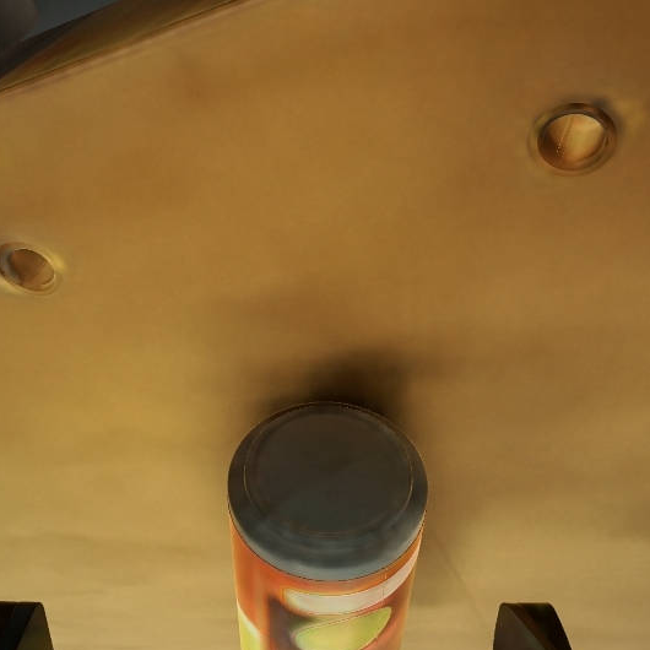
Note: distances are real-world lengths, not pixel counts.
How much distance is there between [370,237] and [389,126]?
16mm

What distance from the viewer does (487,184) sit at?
0.10 metres

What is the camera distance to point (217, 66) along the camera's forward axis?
94mm

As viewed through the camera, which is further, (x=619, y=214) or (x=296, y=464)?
(x=296, y=464)

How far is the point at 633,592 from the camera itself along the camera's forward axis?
0.481ft

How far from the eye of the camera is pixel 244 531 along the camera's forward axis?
0.369ft

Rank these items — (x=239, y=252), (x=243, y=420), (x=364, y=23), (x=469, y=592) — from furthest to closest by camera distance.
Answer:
(x=469, y=592) > (x=243, y=420) > (x=239, y=252) > (x=364, y=23)

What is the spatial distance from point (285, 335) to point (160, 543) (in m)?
0.07

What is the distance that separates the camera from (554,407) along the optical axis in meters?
0.12

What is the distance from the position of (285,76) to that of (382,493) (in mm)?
56

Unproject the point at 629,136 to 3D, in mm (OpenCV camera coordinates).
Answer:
(33, -20, 90)

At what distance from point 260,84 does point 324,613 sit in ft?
0.23

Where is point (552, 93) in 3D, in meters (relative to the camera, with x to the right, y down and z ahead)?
(0.024, -0.025, 0.088)

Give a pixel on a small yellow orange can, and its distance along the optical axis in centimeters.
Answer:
(353, 579), 11.1 centimeters

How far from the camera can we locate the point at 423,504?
0.12 metres

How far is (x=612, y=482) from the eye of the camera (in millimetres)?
128

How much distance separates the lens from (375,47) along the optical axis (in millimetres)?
89

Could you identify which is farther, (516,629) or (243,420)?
(243,420)
